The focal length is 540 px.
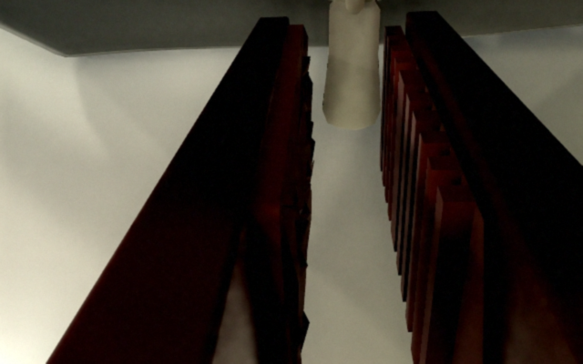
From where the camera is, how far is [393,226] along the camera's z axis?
0.06 meters

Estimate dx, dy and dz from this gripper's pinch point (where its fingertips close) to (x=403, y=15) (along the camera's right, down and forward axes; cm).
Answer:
(0.9, -1.2, 0.4)

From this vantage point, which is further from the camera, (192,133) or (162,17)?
(162,17)

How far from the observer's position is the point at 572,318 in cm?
2.4

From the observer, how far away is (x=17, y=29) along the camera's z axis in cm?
8.6

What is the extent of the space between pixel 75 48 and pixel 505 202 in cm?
8.7

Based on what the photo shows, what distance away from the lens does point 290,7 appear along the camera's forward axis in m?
0.07

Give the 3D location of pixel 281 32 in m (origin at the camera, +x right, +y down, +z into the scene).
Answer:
(-0.001, -0.018, 0.064)

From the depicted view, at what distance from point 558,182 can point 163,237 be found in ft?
0.08

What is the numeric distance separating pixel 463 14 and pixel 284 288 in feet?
0.20

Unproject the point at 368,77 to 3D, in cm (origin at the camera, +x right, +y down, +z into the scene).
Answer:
(0.9, -1.2, 6.4)

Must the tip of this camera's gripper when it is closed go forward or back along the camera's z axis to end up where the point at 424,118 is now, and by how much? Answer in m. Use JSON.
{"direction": "back", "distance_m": 0.030}

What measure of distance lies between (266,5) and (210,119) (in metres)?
0.04

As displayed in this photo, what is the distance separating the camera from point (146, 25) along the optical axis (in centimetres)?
8.6

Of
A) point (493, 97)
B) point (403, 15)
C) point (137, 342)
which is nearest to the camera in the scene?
point (137, 342)

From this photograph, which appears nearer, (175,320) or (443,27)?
(175,320)

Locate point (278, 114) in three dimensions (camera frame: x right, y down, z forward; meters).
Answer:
(-0.001, -0.006, 0.045)

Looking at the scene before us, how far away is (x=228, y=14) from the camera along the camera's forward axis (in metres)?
0.08

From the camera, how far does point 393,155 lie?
2.41 inches

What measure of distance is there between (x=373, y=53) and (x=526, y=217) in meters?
0.04

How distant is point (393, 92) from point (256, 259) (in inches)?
1.34

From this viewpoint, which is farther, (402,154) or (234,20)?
(234,20)

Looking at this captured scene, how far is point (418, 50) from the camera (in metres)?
0.06

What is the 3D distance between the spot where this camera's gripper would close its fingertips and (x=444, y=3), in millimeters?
18

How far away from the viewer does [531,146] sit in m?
0.04

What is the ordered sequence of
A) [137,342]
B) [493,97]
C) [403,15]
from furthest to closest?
[403,15] > [493,97] > [137,342]
